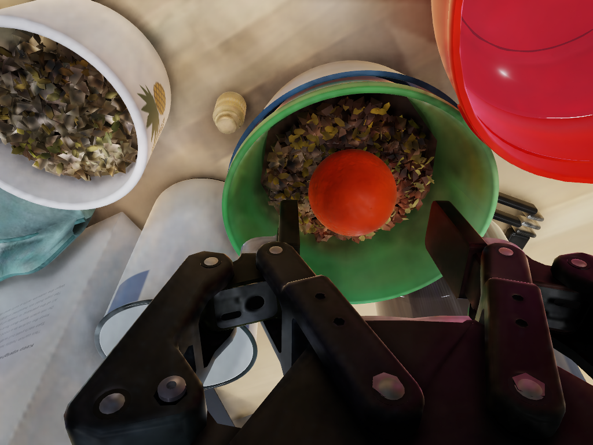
Tell me the sideways distance I'd have to cover to line up with the tan cylinder. Reply in plain English. The sideways correction needed to align the end effector with the tan cylinder is 0.059 m to the left.
Robot, how far are your fingertips from the black bars? Reply in plain English. Straight-line range from the fingertips to the black bars: 0.143 m.
To get my fingers lined up with point [322, 78], which way and how far do I move sideways? Reply in plain English. The lateral offset of point [322, 78] from the gripper fingertips is 0.017 m to the left.
